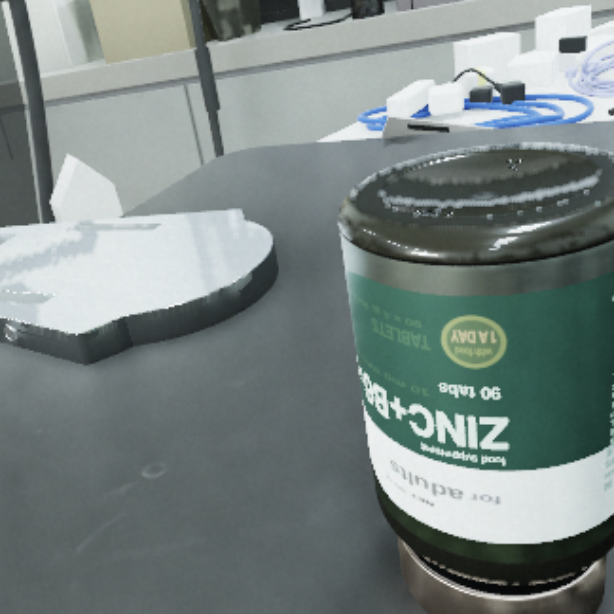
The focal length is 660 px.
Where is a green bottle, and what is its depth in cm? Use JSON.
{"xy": [523, 332], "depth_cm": 12.3}
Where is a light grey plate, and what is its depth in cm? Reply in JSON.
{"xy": [127, 275], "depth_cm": 40.2}
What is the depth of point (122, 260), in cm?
42.9
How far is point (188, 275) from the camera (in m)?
0.383
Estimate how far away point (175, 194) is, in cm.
62.2
